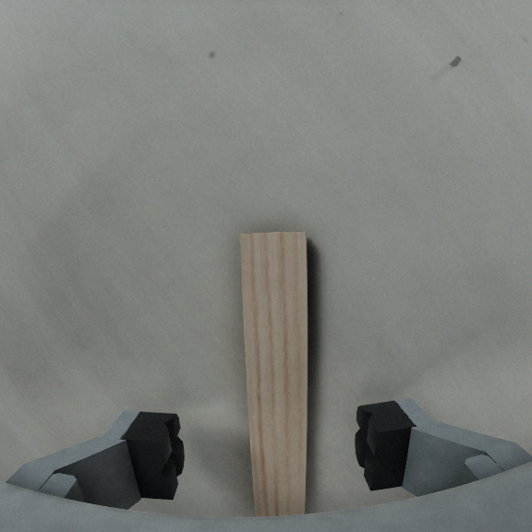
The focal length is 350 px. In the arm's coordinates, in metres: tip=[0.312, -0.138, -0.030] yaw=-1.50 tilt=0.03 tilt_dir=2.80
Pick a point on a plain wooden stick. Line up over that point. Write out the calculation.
Plain wooden stick: at (284, 430)
Spot straight below the gripper: (268, 414)
Offset right in the image: about 0.005 m
Offset up in the image: about -0.006 m
Image right, in the arm's axes = (cos(yaw), sin(yaw)) = (cos(-1.50), sin(-1.50)) = (0.071, -0.997)
Image up, in the arm's axes = (-sin(yaw), cos(yaw)) = (0.997, 0.071)
Move = offset right * image right + offset up * image up = 0.005 * (0.071, -0.997) + (-0.006) * (0.997, 0.071) = (-0.006, -0.005) m
New position = tip + move = (0.312, -0.138) + (-0.006, -0.005) = (0.306, -0.143) m
Distance to move = sqrt((-0.006)^2 + (-0.005)^2) = 0.008 m
Lined up before moving (within 0.02 m)? 0.008 < 0.02, so yes
